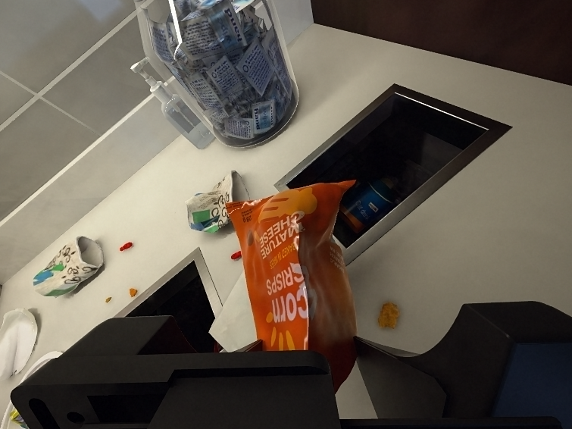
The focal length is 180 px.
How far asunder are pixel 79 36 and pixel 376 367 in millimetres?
630

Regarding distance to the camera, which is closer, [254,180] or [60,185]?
[254,180]

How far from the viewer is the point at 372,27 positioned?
0.390 metres

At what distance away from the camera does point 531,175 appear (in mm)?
214

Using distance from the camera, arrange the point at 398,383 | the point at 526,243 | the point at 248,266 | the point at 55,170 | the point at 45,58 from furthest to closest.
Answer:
the point at 55,170 → the point at 45,58 → the point at 526,243 → the point at 248,266 → the point at 398,383

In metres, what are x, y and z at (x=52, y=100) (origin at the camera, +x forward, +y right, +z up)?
(0.365, -0.464, 0.226)

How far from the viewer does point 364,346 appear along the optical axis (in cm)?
11.0

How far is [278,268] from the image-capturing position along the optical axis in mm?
124

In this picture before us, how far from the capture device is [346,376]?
4.08 inches

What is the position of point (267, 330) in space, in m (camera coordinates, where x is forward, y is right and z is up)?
(0.125, -0.013, -0.080)

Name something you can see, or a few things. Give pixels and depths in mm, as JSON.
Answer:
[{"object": "crumpled paper cup", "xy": [231, 186], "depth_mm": 305}, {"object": "white crumpled plate", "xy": [17, 339], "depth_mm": 406}]

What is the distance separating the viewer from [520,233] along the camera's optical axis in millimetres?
197

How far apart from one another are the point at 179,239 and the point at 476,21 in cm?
60.2

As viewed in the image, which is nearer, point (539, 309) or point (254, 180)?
point (539, 309)

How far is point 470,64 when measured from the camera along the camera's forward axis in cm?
29.7

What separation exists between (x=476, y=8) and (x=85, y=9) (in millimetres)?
626

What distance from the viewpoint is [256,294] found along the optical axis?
0.150 metres

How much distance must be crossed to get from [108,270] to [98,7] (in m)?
0.494
